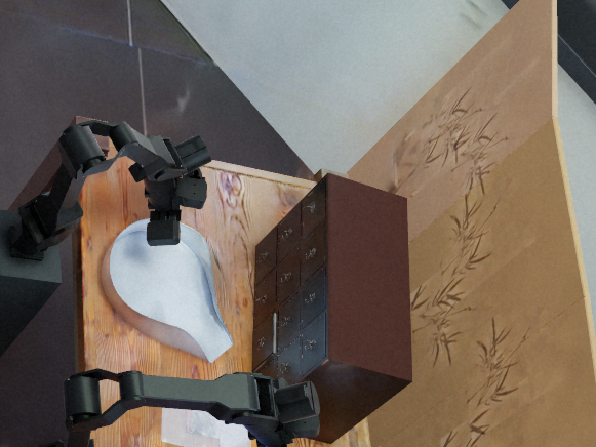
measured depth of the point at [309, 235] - 10.4ft
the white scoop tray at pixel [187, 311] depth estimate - 10.6ft
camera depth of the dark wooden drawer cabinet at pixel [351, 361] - 9.8ft
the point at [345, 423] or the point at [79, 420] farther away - The point at [345, 423]
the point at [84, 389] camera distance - 8.5ft
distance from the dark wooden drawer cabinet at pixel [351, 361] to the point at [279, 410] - 1.1ft
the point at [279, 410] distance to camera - 8.8ft
